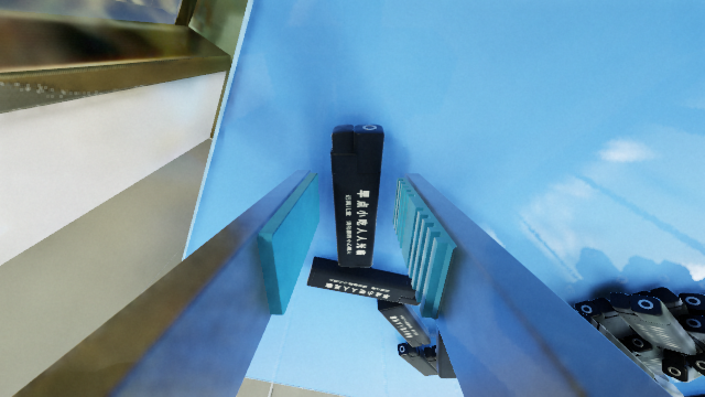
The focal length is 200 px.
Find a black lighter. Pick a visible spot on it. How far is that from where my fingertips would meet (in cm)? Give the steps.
Where the fingertips would meet: at (357, 198), depth ≈ 8.5 cm
Black lighter: at (360, 145), depth ≈ 7.3 cm
Forward = object depth - fingertip depth = 7.3 - 8.5 = -1.2 cm
Right of the fingertips ≈ 0.1 cm
Down from the fingertips ≈ -1.9 cm
Distance = √(forward² + right² + down²) = √((-1.2)² + 0.1² + (-1.9)²) = 2.2 cm
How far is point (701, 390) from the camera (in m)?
0.285
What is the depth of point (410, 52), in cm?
6.7
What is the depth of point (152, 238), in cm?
61.6
